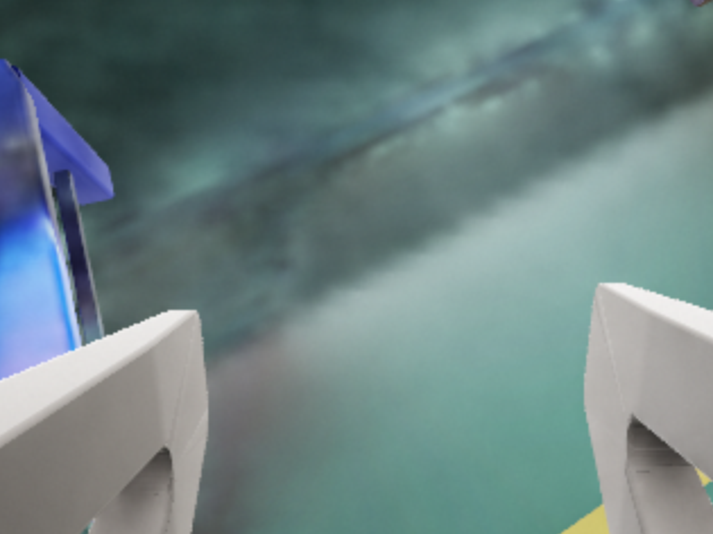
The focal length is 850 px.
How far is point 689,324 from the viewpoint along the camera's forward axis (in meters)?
0.061

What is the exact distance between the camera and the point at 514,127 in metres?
1.075

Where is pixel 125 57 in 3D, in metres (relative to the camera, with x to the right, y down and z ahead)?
(-0.277, -0.252, 1.004)

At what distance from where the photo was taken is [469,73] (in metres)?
1.078

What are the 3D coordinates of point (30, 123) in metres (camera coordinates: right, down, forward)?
(-0.225, -0.100, 0.584)

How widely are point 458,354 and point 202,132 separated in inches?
15.84

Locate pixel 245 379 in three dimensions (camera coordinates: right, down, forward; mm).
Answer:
(-123, 123, 964)

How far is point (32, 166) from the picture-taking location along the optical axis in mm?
575

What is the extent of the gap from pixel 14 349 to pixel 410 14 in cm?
71.1

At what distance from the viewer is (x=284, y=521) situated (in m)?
0.946

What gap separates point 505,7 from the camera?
1104 mm

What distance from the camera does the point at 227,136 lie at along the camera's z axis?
1.008m

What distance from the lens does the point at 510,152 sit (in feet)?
3.503

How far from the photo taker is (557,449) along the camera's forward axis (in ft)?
3.318

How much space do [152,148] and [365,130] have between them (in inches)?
10.10
